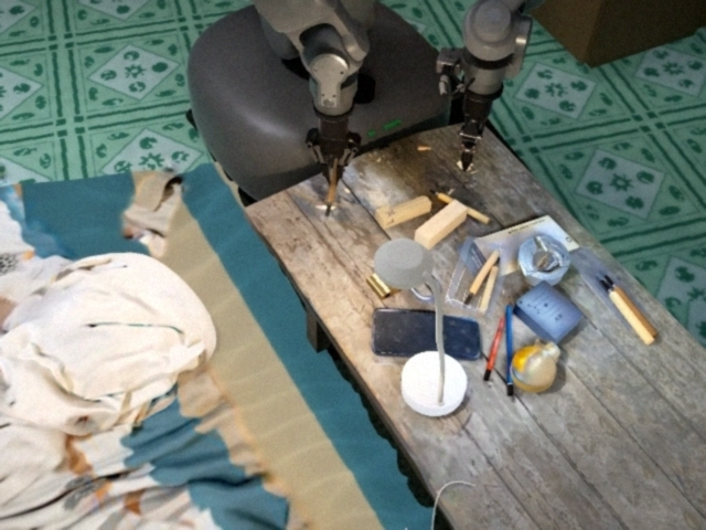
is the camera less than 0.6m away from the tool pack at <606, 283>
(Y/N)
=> N
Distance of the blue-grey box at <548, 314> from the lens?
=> Roughly 1.29m
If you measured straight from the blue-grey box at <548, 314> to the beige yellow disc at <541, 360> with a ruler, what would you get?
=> Roughly 0.09m
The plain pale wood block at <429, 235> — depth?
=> Roughly 1.38m
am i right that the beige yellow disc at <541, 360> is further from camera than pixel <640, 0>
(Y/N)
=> N
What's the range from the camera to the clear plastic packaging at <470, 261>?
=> Roughly 1.38m
